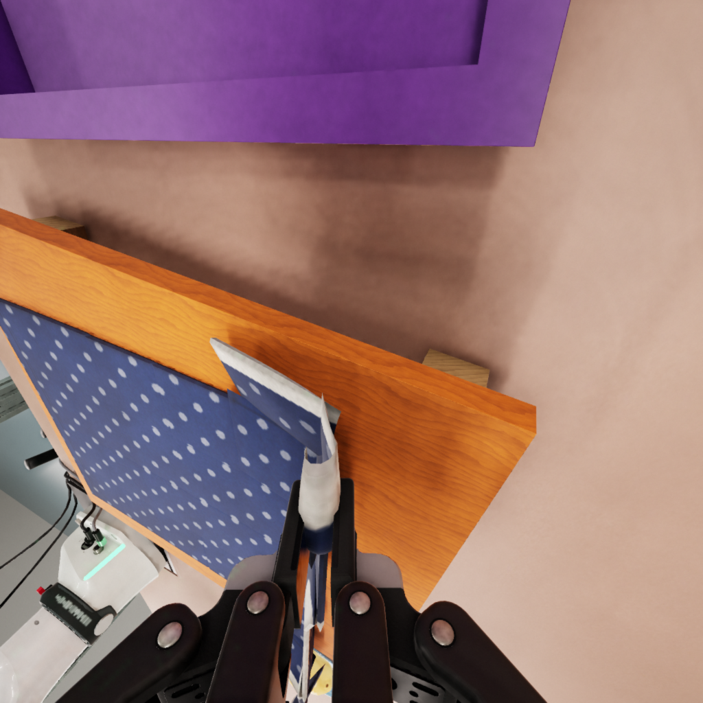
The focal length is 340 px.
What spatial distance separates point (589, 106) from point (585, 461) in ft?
0.646

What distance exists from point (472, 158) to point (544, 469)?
20.4cm

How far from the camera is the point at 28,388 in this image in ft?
1.977

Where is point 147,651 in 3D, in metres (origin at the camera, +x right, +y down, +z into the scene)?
(-0.044, 0.064, 0.073)

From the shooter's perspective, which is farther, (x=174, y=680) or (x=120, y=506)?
(x=120, y=506)

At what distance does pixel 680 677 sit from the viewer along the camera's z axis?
27.8 cm

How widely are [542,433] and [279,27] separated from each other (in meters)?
0.275

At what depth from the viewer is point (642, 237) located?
15.6 cm

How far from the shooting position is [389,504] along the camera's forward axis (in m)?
0.213

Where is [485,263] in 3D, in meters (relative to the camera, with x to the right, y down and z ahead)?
(0.074, -0.048, 0.190)

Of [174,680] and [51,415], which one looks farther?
[51,415]

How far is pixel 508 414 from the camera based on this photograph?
15.5cm

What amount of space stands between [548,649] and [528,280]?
37.2cm

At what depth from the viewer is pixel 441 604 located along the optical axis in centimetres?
8.1

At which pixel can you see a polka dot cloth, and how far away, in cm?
[150, 447], 31.3 cm

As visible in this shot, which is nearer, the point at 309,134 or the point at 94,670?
the point at 94,670

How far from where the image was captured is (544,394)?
0.211 meters

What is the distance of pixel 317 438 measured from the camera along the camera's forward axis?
17.0 centimetres
